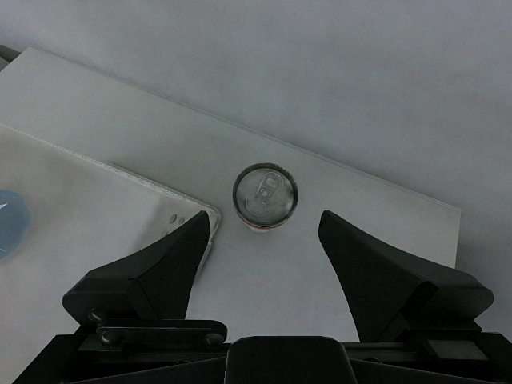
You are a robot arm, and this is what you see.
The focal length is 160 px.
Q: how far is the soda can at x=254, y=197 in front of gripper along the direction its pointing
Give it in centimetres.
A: The soda can at x=254, y=197 is 1.9 centimetres ahead.
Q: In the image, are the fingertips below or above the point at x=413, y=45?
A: The fingertips appear below the point at x=413, y=45 in the image.
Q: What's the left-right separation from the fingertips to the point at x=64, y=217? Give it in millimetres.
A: Around 162 millimetres to the left.
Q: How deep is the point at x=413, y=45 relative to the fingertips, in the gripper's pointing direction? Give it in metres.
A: Around 0.068 metres to go.
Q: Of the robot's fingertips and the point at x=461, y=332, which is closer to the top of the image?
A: The robot's fingertips are closer to the top edge than the point at x=461, y=332.
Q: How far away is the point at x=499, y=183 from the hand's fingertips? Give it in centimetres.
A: Roughly 31.0 centimetres.
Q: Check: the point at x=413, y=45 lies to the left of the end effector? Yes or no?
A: no
